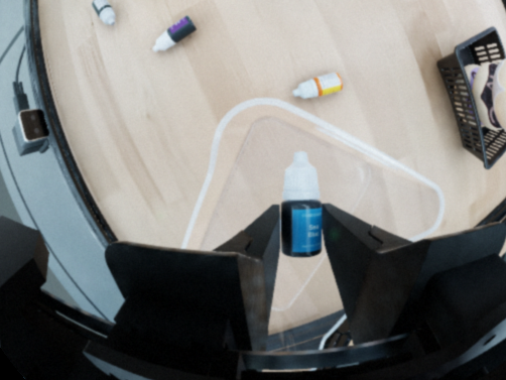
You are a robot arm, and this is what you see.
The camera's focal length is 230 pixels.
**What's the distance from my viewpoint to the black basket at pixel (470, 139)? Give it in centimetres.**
22.2 centimetres from the camera.

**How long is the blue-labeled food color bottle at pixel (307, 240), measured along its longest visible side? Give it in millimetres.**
About 47 millimetres.

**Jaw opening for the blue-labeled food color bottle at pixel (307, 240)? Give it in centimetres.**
About 1.8 centimetres.

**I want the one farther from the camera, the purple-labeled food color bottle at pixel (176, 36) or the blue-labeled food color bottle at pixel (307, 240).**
Farther: the purple-labeled food color bottle

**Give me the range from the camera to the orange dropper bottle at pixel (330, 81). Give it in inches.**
The depth is 8.0 inches.

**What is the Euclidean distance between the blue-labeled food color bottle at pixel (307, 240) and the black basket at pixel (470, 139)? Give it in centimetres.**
They're about 26.8 centimetres apart.

